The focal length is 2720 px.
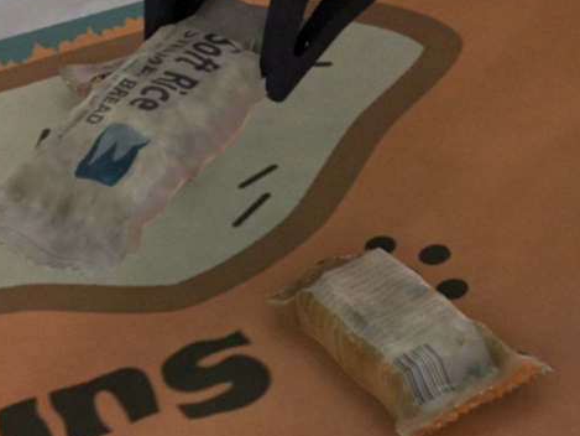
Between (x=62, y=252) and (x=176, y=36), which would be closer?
(x=62, y=252)

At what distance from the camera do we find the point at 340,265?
881 millimetres

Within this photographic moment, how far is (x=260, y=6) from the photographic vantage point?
0.895 meters

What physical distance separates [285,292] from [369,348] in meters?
0.056

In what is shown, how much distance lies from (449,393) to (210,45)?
0.447 ft

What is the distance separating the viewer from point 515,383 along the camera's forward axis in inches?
32.41

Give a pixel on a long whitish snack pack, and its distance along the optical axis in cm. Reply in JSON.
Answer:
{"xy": [152, 100], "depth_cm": 84.0}

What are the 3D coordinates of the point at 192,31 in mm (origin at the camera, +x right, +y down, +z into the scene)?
(-31, -60, 878)

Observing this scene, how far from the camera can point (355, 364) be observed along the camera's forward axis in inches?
33.07

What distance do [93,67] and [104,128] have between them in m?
0.163

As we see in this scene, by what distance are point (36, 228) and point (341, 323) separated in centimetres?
10.0

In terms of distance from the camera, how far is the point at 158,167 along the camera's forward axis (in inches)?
32.47

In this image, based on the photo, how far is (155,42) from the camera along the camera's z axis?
2.863 ft

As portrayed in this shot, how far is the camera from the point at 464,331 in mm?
829

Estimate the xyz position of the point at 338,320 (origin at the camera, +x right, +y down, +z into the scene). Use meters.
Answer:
(0.015, 0.032, 0.844)

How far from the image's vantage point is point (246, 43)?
0.879 metres

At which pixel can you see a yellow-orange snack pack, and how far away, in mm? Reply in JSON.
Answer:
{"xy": [359, 295], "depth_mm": 850}
